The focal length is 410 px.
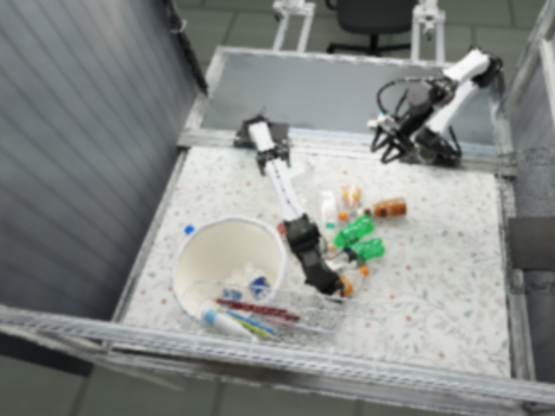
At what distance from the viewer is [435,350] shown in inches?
43.79

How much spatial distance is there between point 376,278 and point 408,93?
562 mm

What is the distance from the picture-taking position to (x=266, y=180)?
1.460 m

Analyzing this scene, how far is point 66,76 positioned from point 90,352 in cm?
73.9

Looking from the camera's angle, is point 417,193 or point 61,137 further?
point 417,193

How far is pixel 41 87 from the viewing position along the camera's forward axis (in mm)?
943

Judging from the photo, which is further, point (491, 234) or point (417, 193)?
point (417, 193)

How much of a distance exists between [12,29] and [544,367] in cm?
145.6

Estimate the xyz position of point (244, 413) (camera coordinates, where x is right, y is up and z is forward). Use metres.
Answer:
(-0.110, -0.854, 1.839)

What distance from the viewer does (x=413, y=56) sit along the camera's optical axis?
1647mm

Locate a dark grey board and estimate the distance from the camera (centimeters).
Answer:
(545,240), 91.4 centimeters

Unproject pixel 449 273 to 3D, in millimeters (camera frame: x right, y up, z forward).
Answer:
(536, -196, 1201)

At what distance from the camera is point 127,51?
1.205 m

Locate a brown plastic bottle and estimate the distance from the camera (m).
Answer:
(388, 208), 1.273 m

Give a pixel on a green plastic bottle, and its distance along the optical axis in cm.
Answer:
[356,235], 125.1 cm

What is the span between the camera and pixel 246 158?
1.518 meters

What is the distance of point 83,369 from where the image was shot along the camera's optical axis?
4.224 feet

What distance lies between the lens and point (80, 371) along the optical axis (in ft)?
4.172

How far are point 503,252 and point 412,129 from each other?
0.525m

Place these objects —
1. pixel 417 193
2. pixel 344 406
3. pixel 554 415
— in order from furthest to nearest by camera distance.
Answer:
pixel 344 406 > pixel 417 193 > pixel 554 415
